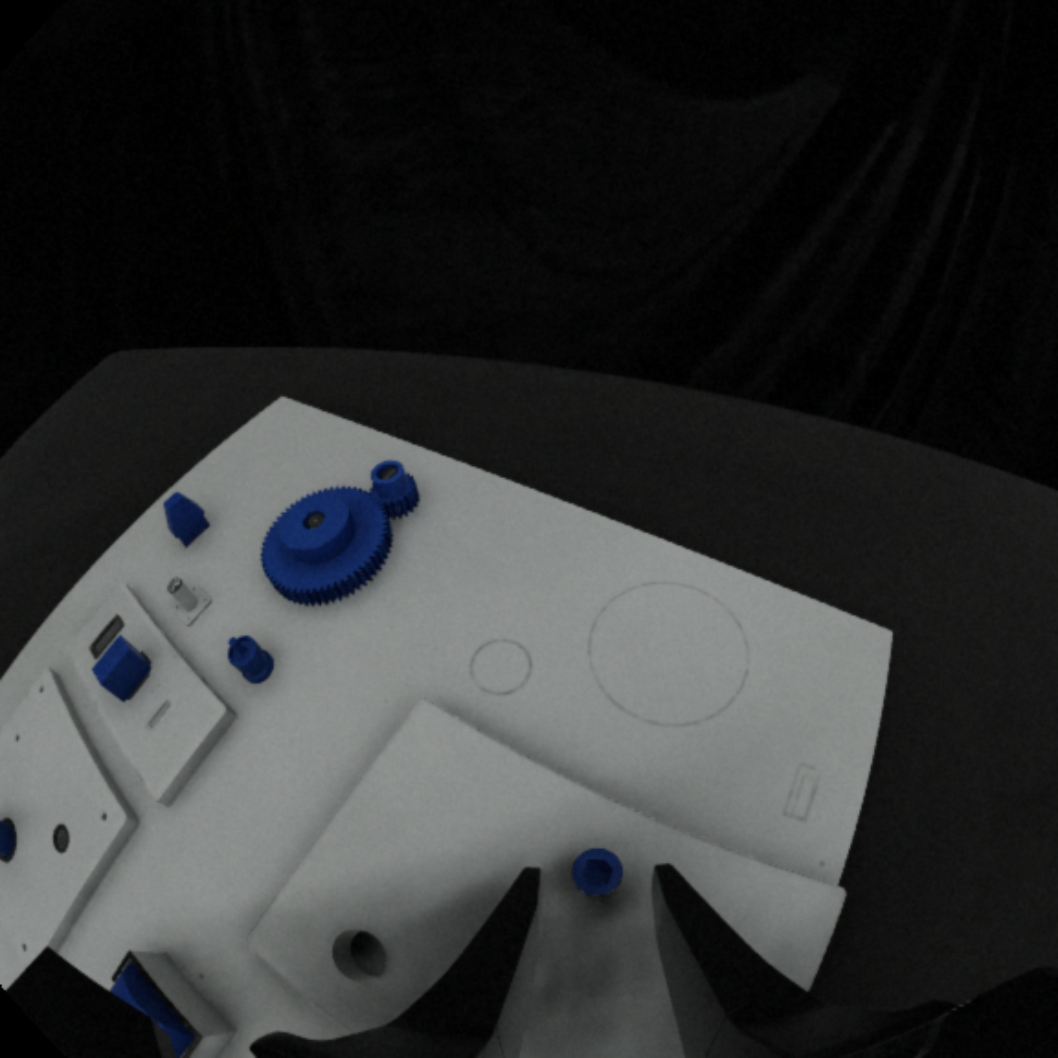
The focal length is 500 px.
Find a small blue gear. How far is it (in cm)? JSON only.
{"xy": [406, 495], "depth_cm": 22.0}
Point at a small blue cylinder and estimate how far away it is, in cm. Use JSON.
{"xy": [601, 873], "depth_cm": 11.0}
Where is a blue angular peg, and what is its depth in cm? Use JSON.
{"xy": [188, 522], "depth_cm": 20.7}
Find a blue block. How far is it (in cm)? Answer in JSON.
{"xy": [120, 660], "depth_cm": 14.0}
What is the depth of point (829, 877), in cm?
12.1
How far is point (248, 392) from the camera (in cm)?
32.6
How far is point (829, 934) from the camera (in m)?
0.098
